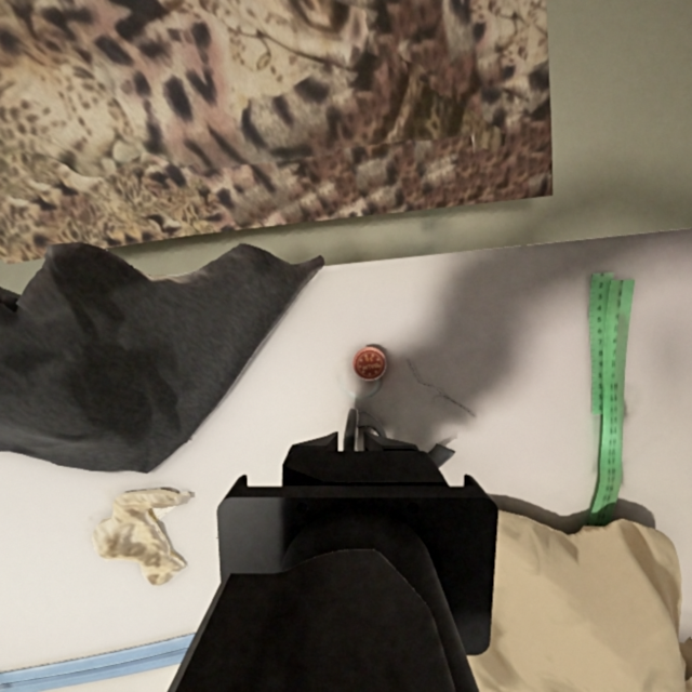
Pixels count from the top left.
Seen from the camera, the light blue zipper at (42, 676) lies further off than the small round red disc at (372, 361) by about 5.5 centimetres.
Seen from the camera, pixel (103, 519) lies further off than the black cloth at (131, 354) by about 3.3 centimetres.
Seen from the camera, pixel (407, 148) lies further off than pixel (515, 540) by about 36.6 centimetres.
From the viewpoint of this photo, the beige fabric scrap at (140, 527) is 21.4 centimetres away.
